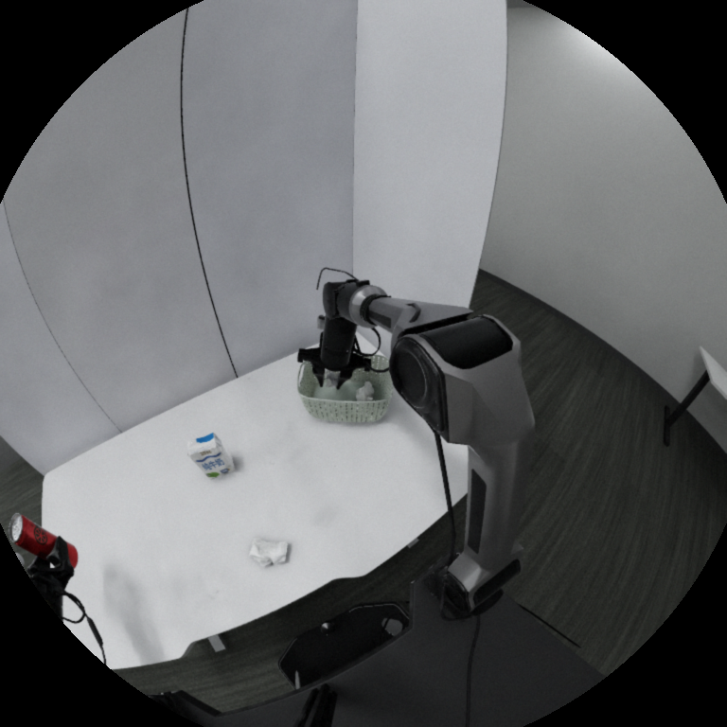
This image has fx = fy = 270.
camera to the white crumpled tissue at 273,554 distance pls
=> Approximately 38.0 cm.
between the spot at pixel 395,588 and the spot at pixel 346,393 which is further from camera
=> The spot at pixel 395,588.
nearer the camera? the spot at pixel 265,131 or the spot at pixel 239,442
=> The spot at pixel 265,131.
When you look at this picture and think about how far things are from the camera, which would you say is nearer, the spot at pixel 239,79 or the spot at pixel 97,500?
=> The spot at pixel 239,79.
what is distance of the spot at pixel 482,458 to the camera
=> Approximately 18.6 cm.
From the white crumpled tissue at 273,554, how far is the spot at pixel 239,79?
=> Approximately 89.3 cm.
